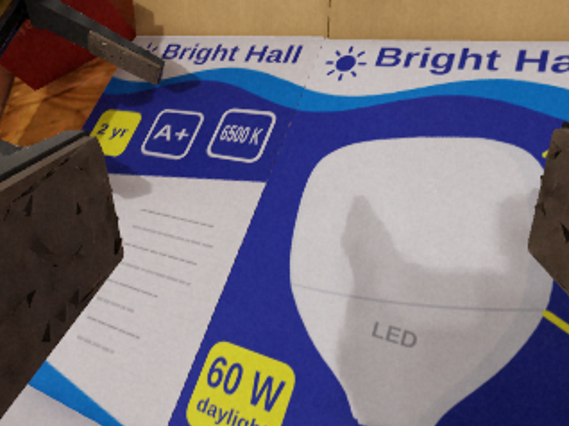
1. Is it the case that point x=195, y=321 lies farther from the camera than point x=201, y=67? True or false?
False
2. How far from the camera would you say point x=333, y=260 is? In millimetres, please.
223 millimetres
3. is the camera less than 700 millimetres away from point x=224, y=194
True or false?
True
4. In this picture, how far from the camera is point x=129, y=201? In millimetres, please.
297 millimetres
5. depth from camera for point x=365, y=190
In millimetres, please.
233 millimetres
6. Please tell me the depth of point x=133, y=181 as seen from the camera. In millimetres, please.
303 millimetres
